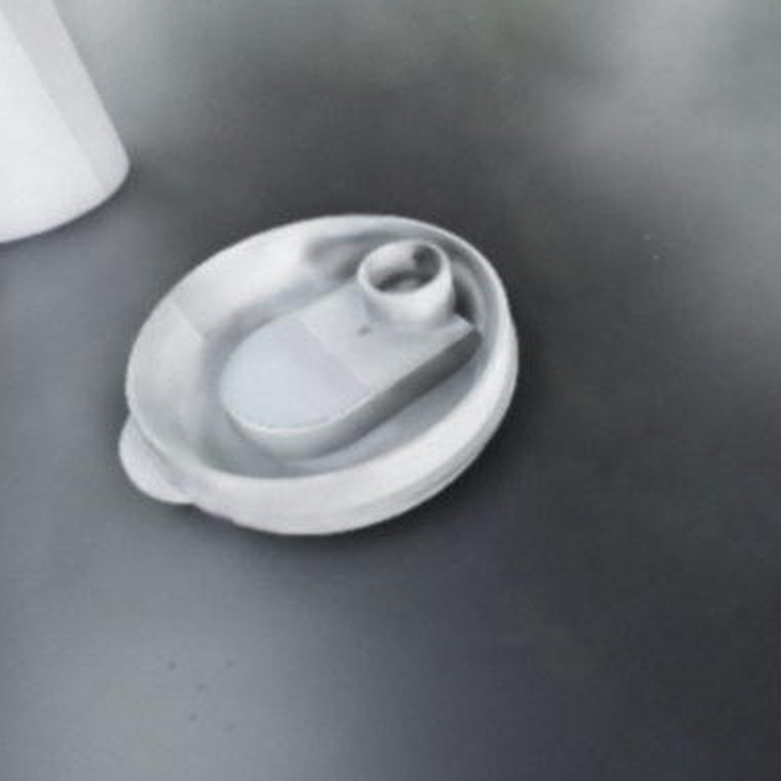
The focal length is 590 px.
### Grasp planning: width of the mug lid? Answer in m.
About 0.086 metres, judging by the image.

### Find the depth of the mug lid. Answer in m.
I'd say 0.135 metres.

